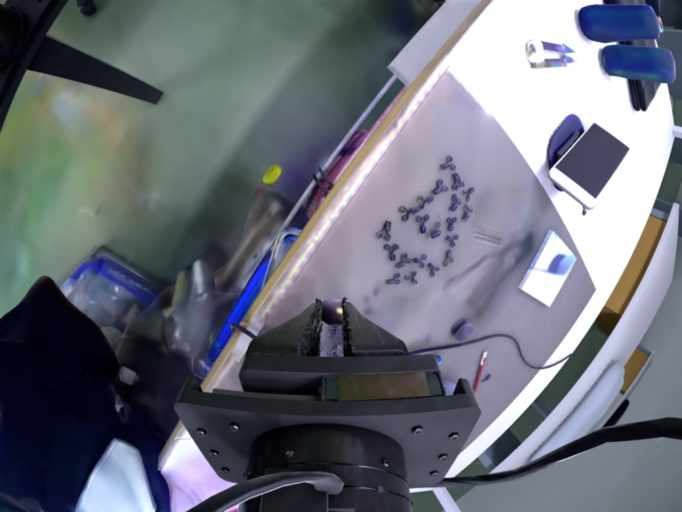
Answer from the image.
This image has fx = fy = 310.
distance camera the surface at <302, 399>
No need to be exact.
0.09 meters
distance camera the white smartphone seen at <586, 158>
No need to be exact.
0.23 meters
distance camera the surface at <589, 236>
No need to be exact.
0.34 meters
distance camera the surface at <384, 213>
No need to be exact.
0.22 meters
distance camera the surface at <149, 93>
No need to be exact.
0.60 meters
